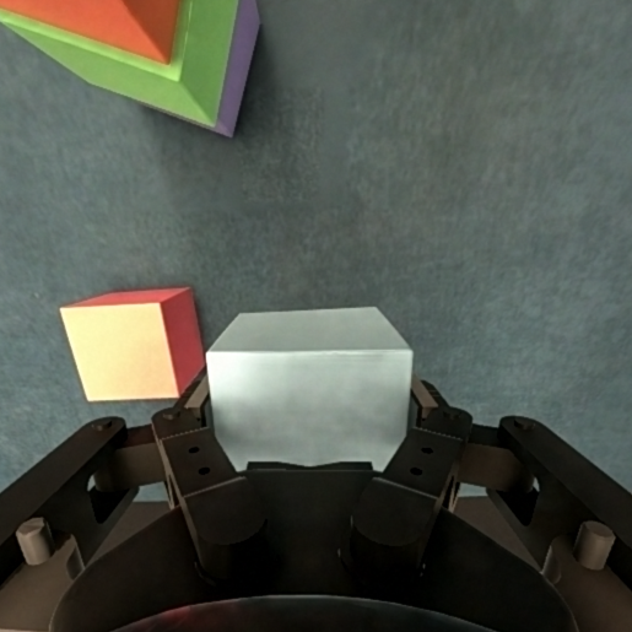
[request] Which direction, left or right, aligns the end effector with the green cube at pixel (200, 68)?
(A) right (B) left
[reply] (B)
[request] Is the cube at pixel (158, 361) on the gripper's right or left side?
(A) left (B) right
[reply] (A)
[request] After a 0.2 m push forward along its pointing axis, is the end effector still shy of the cube at pixel (158, 361)?
(A) Yes (B) No
[reply] (B)
[request] Vertical misalignment, gripper frame, to the green cube at pixel (200, 68): how much and which way?
(A) down 0.13 m (B) up 0.13 m
[reply] (B)
[request] Range to the green cube at pixel (200, 68)?
(A) 0.16 m (B) 0.31 m (C) 0.09 m
[reply] (A)
